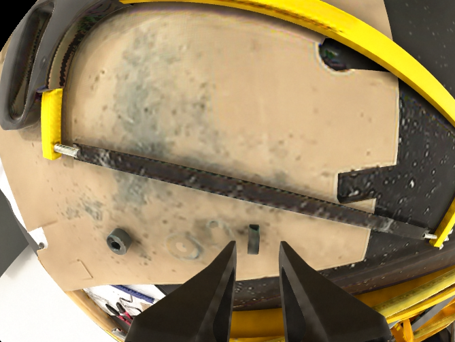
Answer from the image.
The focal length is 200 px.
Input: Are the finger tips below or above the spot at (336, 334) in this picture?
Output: above
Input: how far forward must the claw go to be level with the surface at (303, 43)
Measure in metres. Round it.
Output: 0.02 metres
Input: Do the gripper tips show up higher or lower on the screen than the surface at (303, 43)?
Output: lower
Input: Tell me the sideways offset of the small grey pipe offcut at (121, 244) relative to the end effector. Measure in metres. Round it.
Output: 0.10 metres to the left
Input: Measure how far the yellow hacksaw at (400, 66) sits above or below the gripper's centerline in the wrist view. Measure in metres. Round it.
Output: 0.11 metres up
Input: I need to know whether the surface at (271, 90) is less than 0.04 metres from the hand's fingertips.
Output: nope
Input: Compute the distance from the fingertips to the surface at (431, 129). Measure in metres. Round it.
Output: 0.15 metres
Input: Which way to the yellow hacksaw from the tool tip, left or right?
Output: right
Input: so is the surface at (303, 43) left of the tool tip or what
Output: nope
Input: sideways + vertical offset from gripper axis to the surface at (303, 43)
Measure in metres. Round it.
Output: 0.02 metres to the right, 0.11 metres up
